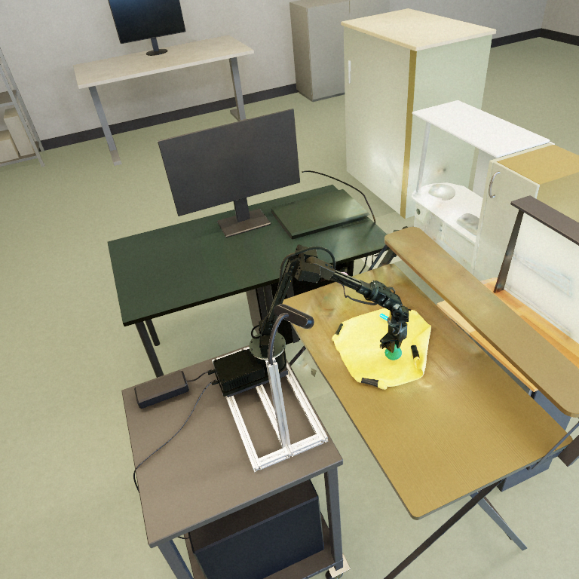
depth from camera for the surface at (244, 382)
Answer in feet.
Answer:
4.3 feet
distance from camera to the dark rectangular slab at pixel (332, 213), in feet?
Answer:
7.0 feet
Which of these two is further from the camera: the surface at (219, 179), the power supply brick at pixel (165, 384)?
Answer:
The surface at (219, 179)
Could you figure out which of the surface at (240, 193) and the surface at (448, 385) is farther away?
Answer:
The surface at (240, 193)
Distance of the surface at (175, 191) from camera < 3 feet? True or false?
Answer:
False
